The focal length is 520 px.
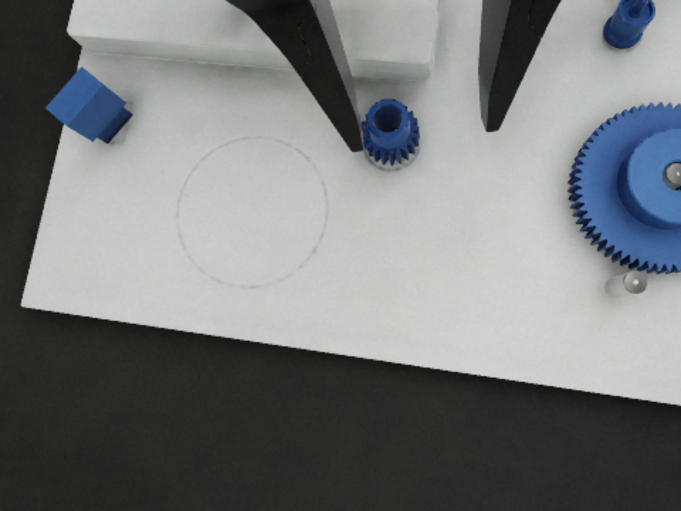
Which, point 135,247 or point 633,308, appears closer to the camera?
point 633,308

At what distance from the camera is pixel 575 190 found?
0.189m

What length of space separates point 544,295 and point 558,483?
0.221 ft

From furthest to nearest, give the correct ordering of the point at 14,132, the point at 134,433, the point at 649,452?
1. the point at 14,132
2. the point at 134,433
3. the point at 649,452

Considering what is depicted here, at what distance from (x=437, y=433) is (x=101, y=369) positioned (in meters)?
0.137

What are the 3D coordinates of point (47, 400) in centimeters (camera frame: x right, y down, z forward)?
(-11.8, 5.9, 21.9)

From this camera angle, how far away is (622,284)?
0.170m

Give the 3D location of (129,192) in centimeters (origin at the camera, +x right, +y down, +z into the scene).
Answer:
(-8.7, -2.6, 22.1)

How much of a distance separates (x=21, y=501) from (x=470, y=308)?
192 mm

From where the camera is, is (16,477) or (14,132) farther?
(14,132)

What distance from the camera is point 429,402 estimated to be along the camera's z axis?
196 mm

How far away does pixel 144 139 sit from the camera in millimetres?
224

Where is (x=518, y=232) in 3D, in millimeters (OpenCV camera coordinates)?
(67, -9, 194)

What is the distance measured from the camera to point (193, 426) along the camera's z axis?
20.8cm

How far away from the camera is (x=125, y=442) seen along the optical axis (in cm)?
21.1

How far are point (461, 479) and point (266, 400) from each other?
79mm

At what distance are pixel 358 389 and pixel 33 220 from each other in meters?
0.157

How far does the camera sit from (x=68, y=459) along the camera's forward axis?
0.214 meters

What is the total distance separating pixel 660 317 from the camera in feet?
0.595

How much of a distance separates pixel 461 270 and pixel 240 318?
8.7 cm

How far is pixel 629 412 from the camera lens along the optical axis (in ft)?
0.604

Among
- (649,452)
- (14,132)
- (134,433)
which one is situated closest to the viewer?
(649,452)
